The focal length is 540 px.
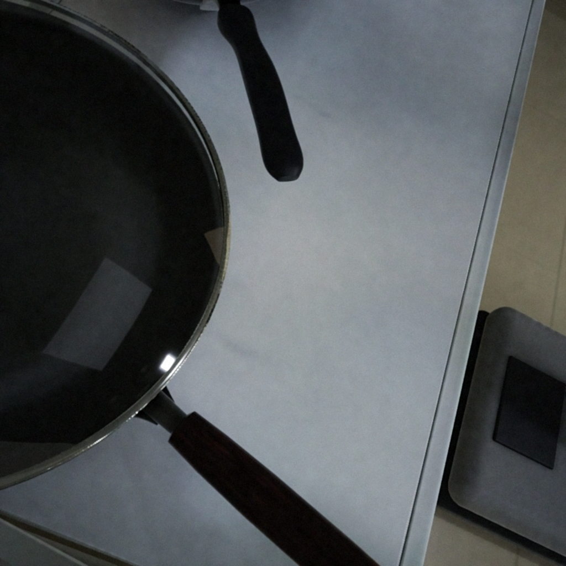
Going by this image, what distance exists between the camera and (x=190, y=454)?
0.30 meters

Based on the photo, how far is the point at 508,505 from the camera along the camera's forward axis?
106.4 cm

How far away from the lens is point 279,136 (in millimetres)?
387

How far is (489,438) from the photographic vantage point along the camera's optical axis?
110.6 cm

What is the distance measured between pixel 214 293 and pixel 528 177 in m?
1.64

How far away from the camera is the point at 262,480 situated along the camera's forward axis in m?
0.29

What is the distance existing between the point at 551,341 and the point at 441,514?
471 millimetres

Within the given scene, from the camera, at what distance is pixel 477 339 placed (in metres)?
1.29

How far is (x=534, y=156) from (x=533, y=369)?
866 mm

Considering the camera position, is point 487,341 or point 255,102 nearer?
point 255,102

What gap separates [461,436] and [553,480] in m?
0.20

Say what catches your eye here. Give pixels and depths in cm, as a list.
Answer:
- black wok (257,481): 29.2 cm

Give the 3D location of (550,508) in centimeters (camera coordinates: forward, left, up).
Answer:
(108.7, -54.3, -45.7)

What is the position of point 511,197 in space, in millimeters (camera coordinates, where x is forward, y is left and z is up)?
(1652, -703, 265)

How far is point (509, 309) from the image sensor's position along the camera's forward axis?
1254 mm

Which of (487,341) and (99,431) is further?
(487,341)

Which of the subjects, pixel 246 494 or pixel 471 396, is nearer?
pixel 246 494

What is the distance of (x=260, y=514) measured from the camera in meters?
0.29
